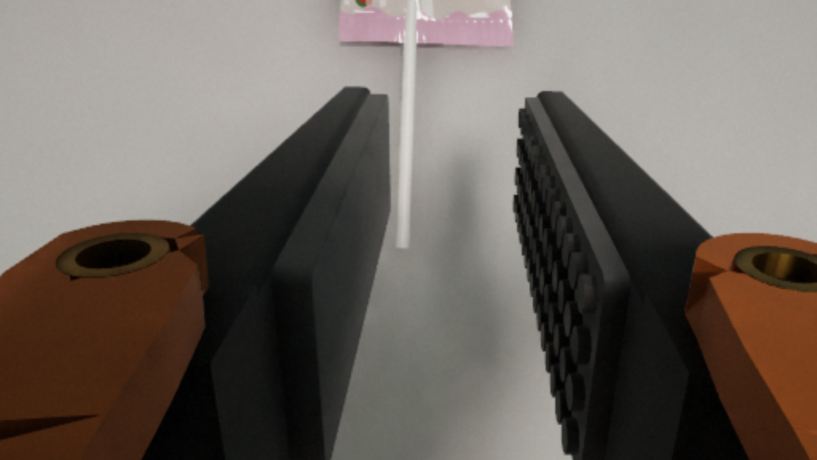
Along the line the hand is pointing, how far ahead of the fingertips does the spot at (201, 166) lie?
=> about 5.2 centimetres
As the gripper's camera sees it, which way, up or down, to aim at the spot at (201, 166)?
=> down
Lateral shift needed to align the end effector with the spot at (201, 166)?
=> 6.2 centimetres left
